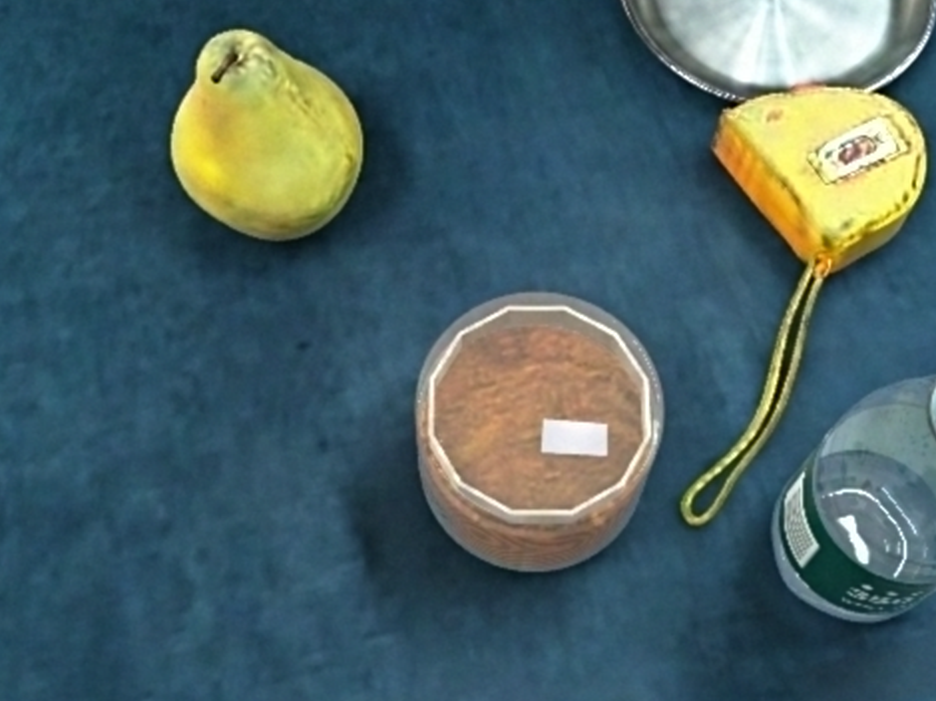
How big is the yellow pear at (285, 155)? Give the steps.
Physical size ≈ 7.2 cm
Endpoints: (187, 94), (348, 195)
Size in pixels = sqrt((348 - 187)^2 + (195 - 94)^2) = 190 px
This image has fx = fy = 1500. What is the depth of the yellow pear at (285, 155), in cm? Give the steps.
Depth = focal length * physical size / size in pixels = 1500 * 7.2 / 190 = 56.8 cm
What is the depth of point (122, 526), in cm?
56.0
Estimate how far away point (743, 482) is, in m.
0.566
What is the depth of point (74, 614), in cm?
54.6
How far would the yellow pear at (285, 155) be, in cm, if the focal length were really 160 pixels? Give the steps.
Depth = focal length * physical size / size in pixels = 160 * 7.2 / 190 = 6.1 cm
